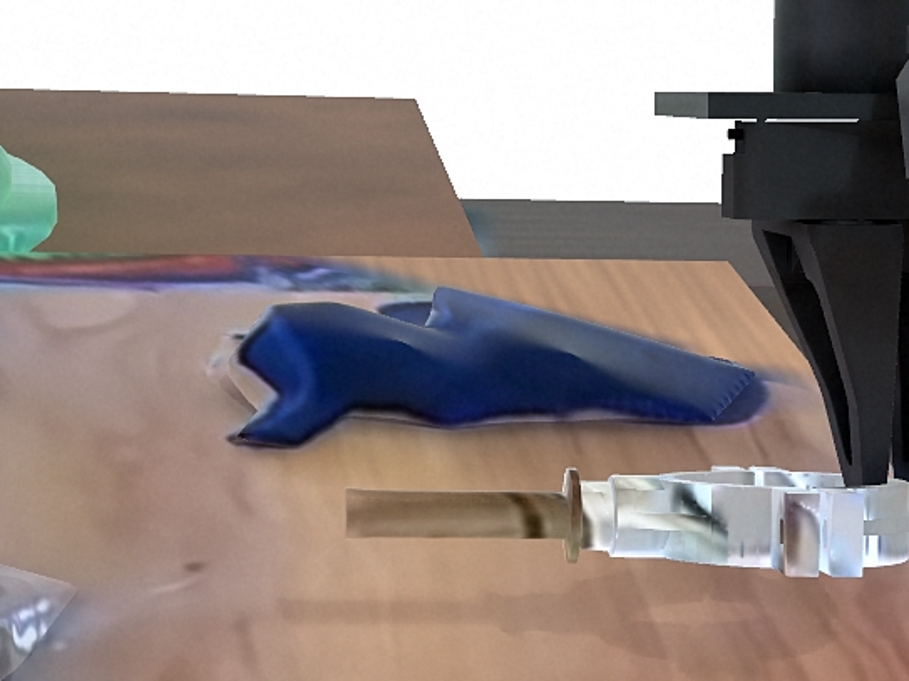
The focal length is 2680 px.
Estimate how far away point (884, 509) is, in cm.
60.8
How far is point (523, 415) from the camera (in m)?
0.82
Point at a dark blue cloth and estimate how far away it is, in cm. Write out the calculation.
Position in the image: (434, 362)
Opposite edges: (227, 374), (679, 348)
Size in pixels = √((679 - 227)² + (374 - 348)²) = 453 px
True size ≈ 15.1 cm
Depth = focal length × true size / size in pixels = 2680 × 15.1 / 453 = 89.3 cm
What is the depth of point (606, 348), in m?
0.86
